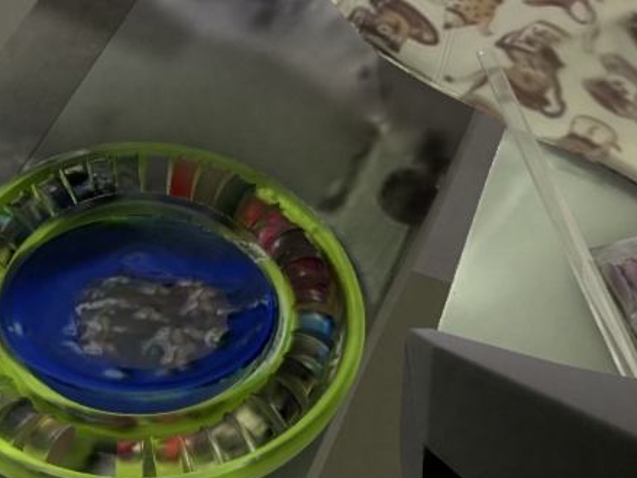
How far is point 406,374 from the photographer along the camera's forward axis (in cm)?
12.7

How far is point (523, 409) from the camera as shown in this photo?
0.271ft

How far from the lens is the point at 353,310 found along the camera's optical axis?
0.47 meters

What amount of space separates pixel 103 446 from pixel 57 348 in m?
0.04

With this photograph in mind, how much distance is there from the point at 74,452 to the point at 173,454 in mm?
42

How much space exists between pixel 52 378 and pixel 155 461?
0.05 meters

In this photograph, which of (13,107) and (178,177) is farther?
(13,107)

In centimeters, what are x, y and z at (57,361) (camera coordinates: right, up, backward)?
(-9.6, -4.5, -45.9)

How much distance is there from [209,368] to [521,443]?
14.96 inches

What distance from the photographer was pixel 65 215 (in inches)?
19.26

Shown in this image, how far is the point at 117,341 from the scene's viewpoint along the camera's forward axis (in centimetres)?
46.5

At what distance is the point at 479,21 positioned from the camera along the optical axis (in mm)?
491

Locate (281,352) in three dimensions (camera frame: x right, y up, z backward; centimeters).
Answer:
(-1.4, -4.2, -46.1)

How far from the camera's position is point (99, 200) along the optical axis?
1.620 feet

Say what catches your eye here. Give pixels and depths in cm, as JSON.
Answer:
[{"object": "neon green bobbin ring", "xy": [313, 291], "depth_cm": 47.4}]

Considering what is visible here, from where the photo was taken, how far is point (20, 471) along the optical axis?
0.43 metres
